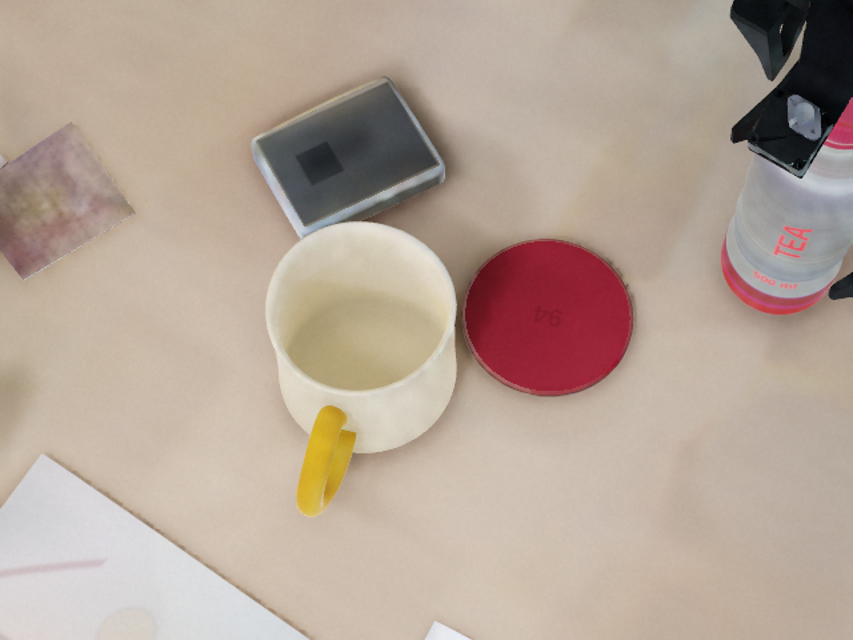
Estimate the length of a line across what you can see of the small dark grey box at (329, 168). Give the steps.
Physical size ≈ 9.2 cm
Opposite edges: (276, 195), (419, 124)
Size in the image = √((419 − 276)² + (195 − 124)²) = 160 px
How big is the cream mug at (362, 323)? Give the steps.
Physical size ≈ 12.2 cm
Opposite edges: (346, 222), (384, 450)
Size in the image = √((384 − 346)² + (450 − 222)²) = 231 px
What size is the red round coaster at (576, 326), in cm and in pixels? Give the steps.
Physical size ≈ 9.5 cm
Opposite edges: (461, 318), (633, 318)
Size in the image = 633 − 461 = 172 px
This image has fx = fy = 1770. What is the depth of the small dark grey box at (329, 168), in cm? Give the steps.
Depth = focal length × physical size ÷ size in the image = 1770 × 9.2 ÷ 160 = 101.8 cm
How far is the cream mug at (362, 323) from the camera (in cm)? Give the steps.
Depth = focal length × physical size ÷ size in the image = 1770 × 12.2 ÷ 231 = 93.5 cm
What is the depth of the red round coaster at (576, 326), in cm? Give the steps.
Depth = focal length × physical size ÷ size in the image = 1770 × 9.5 ÷ 172 = 97.8 cm
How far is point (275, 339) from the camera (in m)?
0.876
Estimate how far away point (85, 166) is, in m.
1.013
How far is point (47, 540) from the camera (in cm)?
92.0
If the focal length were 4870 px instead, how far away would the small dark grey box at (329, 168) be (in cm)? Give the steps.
Depth = focal length × physical size ÷ size in the image = 4870 × 9.2 ÷ 160 = 280.0 cm
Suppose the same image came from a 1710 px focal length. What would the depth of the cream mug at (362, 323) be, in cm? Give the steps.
Depth = focal length × physical size ÷ size in the image = 1710 × 12.2 ÷ 231 = 90.3 cm
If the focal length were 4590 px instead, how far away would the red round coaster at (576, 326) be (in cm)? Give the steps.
Depth = focal length × physical size ÷ size in the image = 4590 × 9.5 ÷ 172 = 253.5 cm
